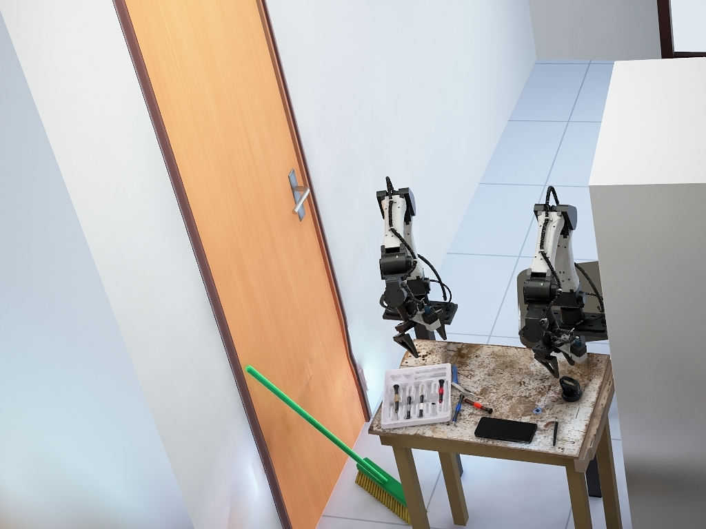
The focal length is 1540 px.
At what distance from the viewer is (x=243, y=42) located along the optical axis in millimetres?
4207

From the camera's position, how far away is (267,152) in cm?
438.9

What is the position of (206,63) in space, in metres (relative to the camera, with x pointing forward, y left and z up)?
(4.016, 0.381, 0.523)

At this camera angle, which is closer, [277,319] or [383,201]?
[383,201]

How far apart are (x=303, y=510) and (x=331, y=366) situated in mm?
468

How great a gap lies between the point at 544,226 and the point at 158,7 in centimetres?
113.6

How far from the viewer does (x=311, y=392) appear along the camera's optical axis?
479.9cm

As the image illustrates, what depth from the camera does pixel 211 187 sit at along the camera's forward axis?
408.6 cm

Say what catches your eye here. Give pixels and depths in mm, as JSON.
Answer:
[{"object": "black phone", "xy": [525, 431], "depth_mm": 4049}, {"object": "green broom", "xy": [377, 484], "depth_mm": 4913}, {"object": "black suction cup", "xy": [570, 391], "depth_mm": 4130}, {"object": "white plastic tool tray", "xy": [388, 415], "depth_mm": 4191}]

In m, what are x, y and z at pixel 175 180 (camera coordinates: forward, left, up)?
(3.879, 0.446, 0.212)

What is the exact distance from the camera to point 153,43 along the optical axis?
12.326 feet

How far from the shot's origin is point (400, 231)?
4.160 metres

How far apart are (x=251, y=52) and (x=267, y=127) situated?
0.772ft

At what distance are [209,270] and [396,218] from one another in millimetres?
526

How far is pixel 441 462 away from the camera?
4.631 metres

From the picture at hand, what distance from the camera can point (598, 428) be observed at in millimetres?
4048

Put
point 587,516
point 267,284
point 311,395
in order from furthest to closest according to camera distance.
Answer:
point 311,395 → point 267,284 → point 587,516

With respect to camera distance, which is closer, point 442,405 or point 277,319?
point 442,405
